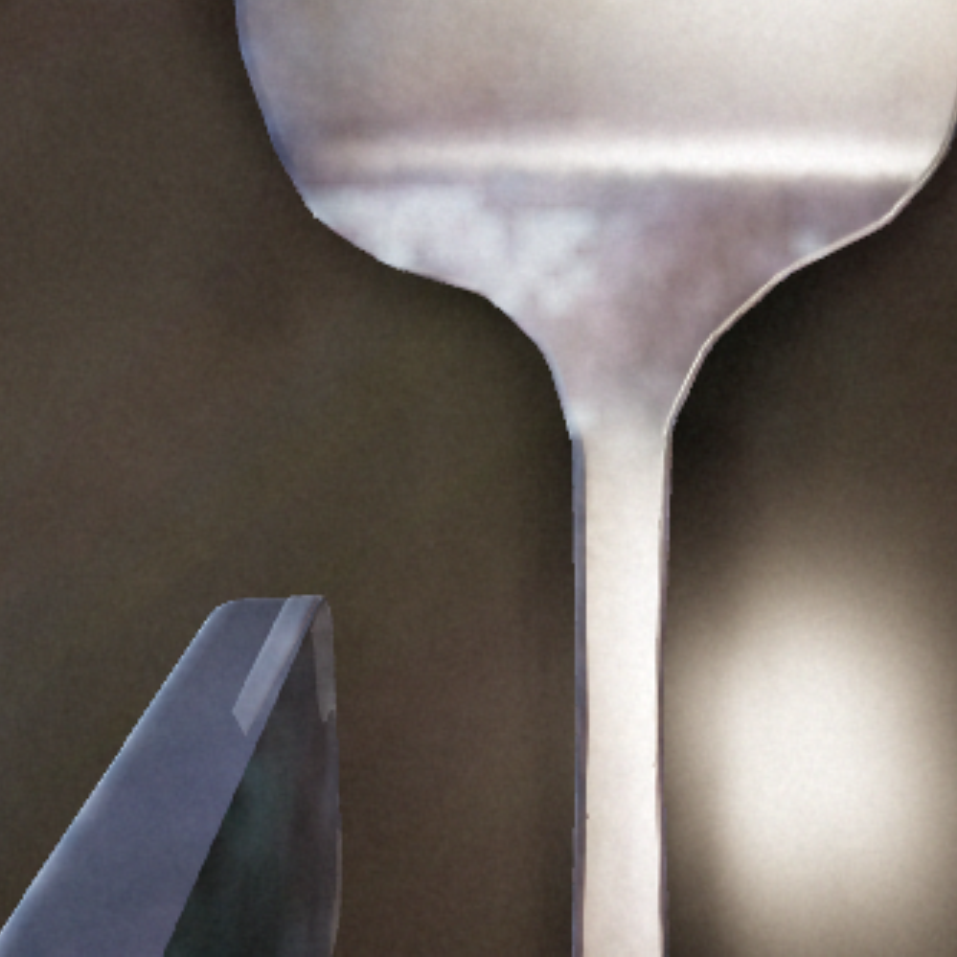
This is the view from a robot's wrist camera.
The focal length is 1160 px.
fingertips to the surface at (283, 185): 6.4 cm
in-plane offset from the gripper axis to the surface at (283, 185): 3.1 cm to the left, 3.3 cm up
